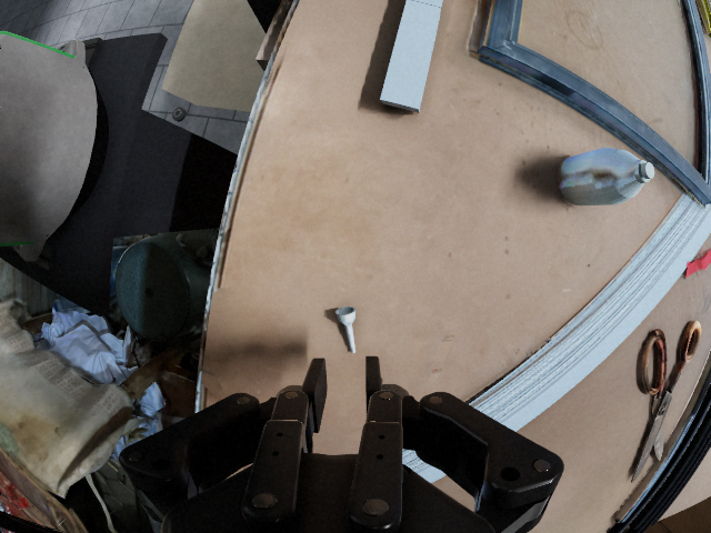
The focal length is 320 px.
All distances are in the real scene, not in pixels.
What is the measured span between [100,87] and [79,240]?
128mm

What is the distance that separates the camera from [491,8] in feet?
0.522

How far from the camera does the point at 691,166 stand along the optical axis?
0.165 m

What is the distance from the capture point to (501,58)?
170 mm

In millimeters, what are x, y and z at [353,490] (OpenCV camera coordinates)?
(0, 53, 63)

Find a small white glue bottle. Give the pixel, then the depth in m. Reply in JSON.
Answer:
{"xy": [592, 180], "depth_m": 0.149}

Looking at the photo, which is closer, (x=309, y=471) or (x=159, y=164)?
(x=309, y=471)

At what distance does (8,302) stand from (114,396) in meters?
0.597

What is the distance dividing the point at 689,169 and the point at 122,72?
0.492m

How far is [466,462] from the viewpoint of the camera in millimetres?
87

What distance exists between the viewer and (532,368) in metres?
0.203

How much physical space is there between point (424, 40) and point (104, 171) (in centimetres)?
24.5

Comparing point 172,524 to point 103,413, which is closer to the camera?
point 172,524

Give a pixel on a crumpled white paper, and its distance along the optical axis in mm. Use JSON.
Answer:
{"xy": [87, 334], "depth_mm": 722}

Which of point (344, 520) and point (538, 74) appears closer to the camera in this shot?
point (344, 520)

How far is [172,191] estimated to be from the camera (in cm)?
34.5

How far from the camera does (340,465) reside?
79 mm

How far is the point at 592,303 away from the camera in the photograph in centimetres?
19.7

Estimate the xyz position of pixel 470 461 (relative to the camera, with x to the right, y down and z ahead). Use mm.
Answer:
(38, 65, 87)

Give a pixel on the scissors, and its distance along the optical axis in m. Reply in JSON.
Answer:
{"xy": [653, 440], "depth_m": 0.211}
